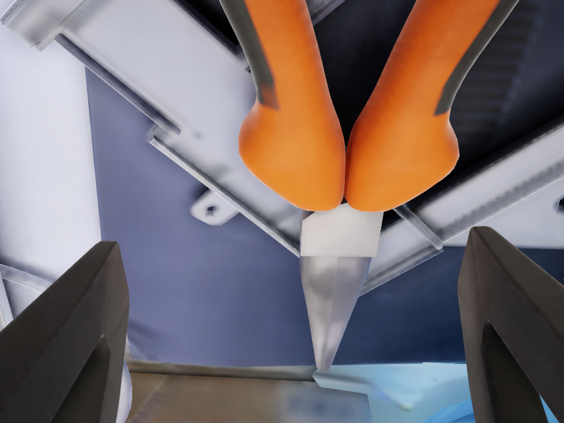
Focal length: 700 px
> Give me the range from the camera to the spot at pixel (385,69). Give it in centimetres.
About 13.2 cm
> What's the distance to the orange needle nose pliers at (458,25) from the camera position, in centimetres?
About 11.5 cm
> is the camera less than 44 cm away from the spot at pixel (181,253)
Yes
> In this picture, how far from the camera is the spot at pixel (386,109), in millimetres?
About 129 mm
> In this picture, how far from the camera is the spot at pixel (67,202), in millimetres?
About 179 mm
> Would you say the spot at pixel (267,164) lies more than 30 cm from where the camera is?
No
